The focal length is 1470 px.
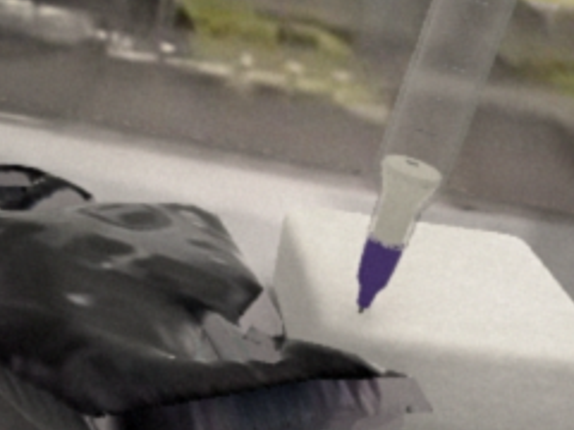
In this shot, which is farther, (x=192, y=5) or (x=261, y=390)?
(x=192, y=5)

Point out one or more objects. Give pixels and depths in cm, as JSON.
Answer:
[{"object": "syringe", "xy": [402, 168], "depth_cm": 20.9}]

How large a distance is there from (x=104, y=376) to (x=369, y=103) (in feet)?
0.684

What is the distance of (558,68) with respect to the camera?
0.367 meters

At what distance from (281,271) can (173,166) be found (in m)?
0.094

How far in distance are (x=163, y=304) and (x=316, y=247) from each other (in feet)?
0.175

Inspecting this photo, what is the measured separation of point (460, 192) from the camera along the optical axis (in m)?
0.379

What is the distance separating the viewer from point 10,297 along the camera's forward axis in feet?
0.624

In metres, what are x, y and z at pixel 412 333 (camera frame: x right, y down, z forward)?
(0.019, 0.018, 0.218)

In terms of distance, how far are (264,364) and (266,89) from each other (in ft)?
0.631

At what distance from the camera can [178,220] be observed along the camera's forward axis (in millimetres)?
237

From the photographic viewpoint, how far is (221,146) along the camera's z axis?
0.380 metres

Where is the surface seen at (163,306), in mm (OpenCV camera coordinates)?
(-17, 12, 202)

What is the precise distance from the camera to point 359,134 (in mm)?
377

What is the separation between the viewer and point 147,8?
0.374 meters

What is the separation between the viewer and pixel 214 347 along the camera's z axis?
0.686 feet
